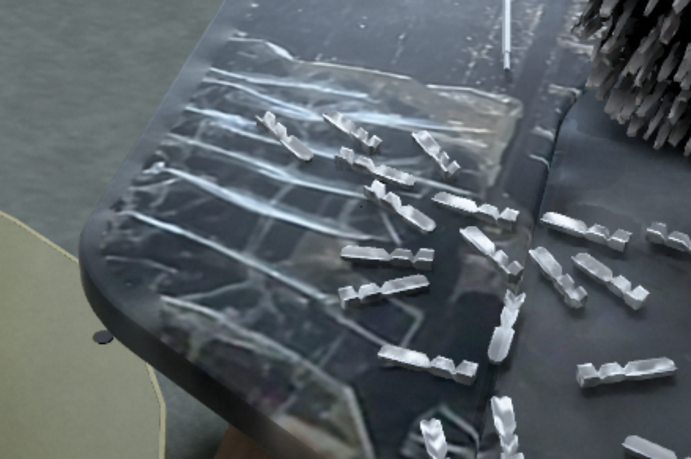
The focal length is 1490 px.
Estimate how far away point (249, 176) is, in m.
0.29
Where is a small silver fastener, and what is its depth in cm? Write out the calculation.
Location: (657, 368)
Edge pixels: (576, 377), (673, 363)
Apparent span = √((673 - 576)² + (377 - 363)²) = 98 px
Actual span ≈ 1.7 cm
Distance from the camera = focal length × actual span / apparent span = 1490 × 1.7 / 98 = 25.8 cm
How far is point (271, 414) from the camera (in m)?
0.24
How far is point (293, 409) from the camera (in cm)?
23.8
